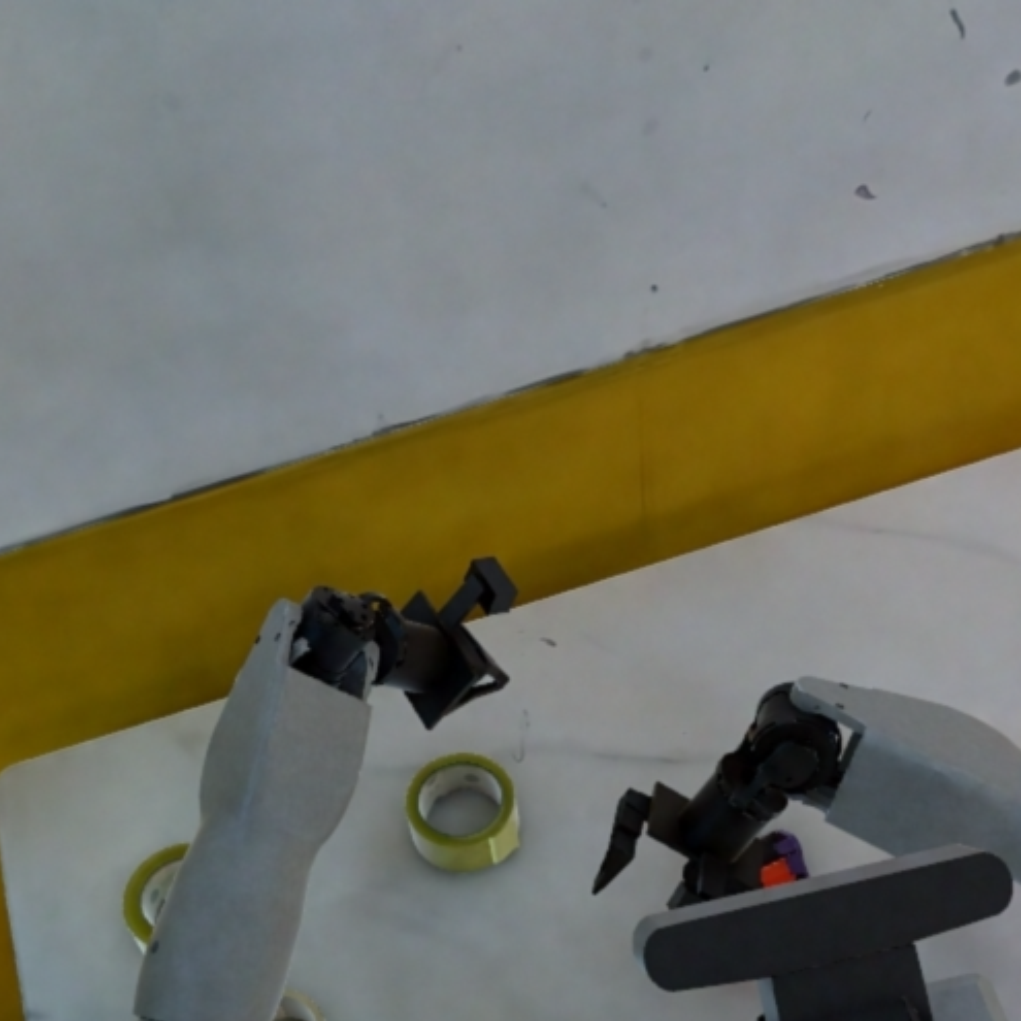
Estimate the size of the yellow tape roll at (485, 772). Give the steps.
True size ~ 11.2 cm
Edges: (448, 754), (477, 869)
Size in pixels = sqrt((477 - 448)**2 + (869 - 754)**2) = 119 px
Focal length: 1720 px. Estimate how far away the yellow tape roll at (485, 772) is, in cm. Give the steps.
Depth = focal length * true size / size in pixels = 1720 * 11.2 / 119 = 161.9 cm
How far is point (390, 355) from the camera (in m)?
1.569
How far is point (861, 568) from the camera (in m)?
1.767
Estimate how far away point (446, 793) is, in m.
1.651
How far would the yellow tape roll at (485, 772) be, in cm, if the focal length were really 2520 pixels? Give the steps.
Depth = focal length * true size / size in pixels = 2520 * 11.2 / 119 = 237.2 cm
